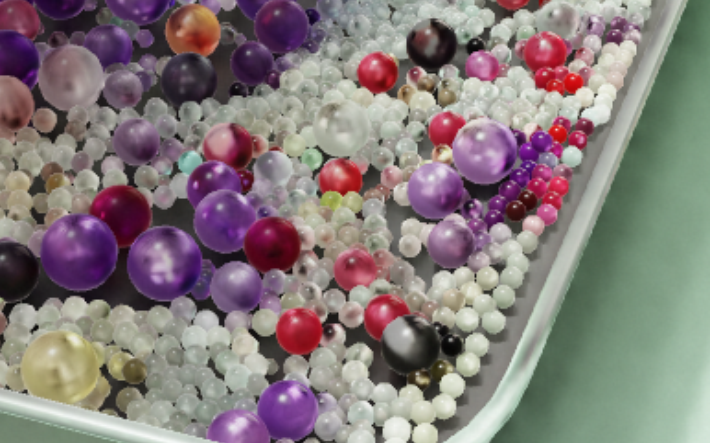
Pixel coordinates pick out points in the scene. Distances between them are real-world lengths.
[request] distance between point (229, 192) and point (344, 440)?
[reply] roughly 57mm
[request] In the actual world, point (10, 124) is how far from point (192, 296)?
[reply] roughly 61mm
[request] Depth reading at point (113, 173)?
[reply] roughly 303mm
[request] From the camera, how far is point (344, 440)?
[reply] roughly 248mm
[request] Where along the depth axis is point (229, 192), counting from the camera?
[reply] roughly 285mm
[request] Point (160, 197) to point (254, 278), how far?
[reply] roughly 35mm
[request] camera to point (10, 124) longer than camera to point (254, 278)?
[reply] yep
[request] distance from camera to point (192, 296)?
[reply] roughly 283mm
